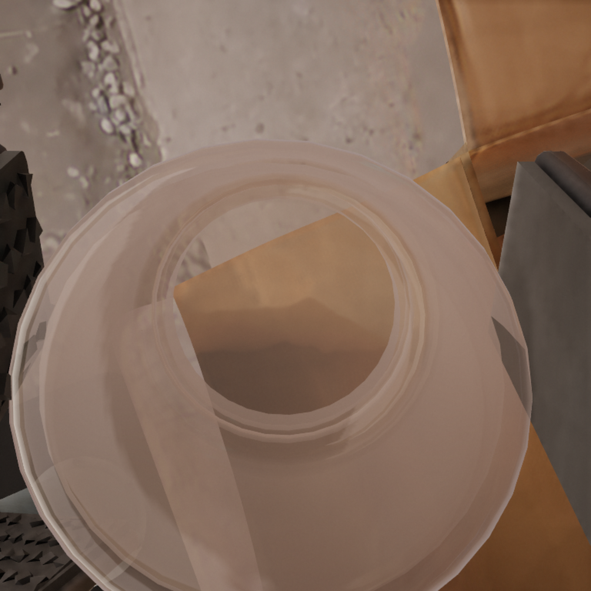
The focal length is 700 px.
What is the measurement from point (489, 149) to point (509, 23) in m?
0.051

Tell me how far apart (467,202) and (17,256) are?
0.233m

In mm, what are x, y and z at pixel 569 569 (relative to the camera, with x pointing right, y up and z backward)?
(107, -107, -275)

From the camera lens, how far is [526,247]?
0.265 feet

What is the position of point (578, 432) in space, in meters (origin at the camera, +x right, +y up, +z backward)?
(0.027, -0.013, -0.066)

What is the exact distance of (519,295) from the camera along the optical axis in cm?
8.3

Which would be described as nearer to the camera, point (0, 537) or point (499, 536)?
point (0, 537)

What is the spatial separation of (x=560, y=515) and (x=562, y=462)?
0.232m

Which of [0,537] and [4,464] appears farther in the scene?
[4,464]

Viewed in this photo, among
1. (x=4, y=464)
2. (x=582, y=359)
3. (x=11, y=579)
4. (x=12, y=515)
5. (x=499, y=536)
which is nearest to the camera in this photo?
(x=582, y=359)

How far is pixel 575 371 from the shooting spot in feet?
0.220

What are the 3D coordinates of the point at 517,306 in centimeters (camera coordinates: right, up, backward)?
(2.6, -0.1, -8.4)

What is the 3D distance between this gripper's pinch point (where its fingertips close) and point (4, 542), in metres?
0.098

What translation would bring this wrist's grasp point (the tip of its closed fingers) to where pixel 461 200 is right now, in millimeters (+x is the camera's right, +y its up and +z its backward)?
(71, 32, -197)

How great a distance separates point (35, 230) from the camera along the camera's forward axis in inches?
3.36

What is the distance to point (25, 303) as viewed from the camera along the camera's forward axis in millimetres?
82

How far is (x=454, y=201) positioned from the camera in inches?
11.31

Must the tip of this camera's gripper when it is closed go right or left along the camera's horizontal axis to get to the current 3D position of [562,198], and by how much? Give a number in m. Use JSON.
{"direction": "right", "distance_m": 0.031}

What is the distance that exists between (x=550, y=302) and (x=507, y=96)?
0.772 ft

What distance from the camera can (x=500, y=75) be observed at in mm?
285

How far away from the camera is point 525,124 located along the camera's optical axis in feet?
0.942

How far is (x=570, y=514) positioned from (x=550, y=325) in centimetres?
23.5

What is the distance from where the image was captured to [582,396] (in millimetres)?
65

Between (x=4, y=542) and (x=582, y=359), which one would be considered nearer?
(x=582, y=359)

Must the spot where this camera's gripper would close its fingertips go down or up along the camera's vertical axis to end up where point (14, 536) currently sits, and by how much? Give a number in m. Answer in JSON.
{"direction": "down", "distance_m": 0.056}

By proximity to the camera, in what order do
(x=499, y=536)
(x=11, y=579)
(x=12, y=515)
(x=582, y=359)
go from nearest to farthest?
1. (x=582, y=359)
2. (x=11, y=579)
3. (x=12, y=515)
4. (x=499, y=536)

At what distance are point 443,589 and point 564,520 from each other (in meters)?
0.055
